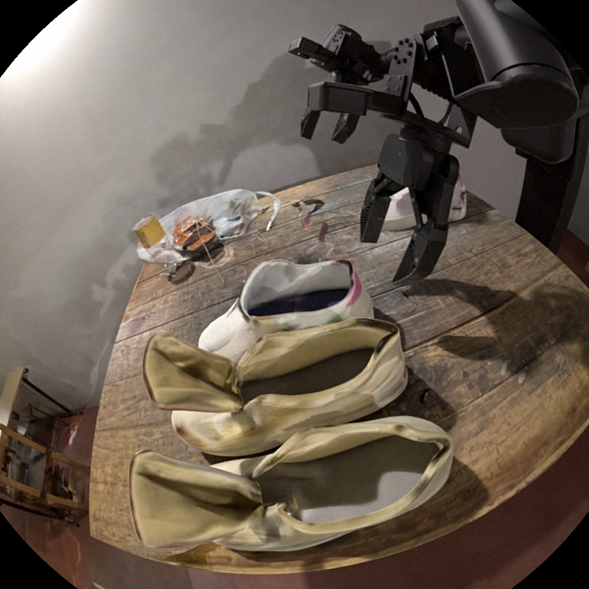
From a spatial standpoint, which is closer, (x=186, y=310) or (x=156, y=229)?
(x=186, y=310)

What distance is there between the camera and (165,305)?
19.84 inches

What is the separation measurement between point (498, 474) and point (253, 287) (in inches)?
14.49

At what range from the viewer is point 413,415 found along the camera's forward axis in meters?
0.242

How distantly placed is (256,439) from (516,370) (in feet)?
1.082

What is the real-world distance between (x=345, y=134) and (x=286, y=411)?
1.410ft

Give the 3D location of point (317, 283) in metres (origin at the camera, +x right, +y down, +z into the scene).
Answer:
(0.032, -0.016, 0.355)

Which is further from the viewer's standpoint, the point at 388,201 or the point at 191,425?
the point at 388,201

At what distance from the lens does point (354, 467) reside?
0.650 ft

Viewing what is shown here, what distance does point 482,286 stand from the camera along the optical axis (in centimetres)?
32.5

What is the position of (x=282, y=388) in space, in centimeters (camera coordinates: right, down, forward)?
(-1.4, 11.0, 28.1)

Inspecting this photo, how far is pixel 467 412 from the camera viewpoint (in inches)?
8.67

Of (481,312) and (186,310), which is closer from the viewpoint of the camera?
(481,312)

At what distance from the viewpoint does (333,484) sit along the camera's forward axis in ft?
0.630

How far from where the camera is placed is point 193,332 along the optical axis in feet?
1.390

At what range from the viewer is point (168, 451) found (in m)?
0.276

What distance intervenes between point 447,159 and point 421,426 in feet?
0.784
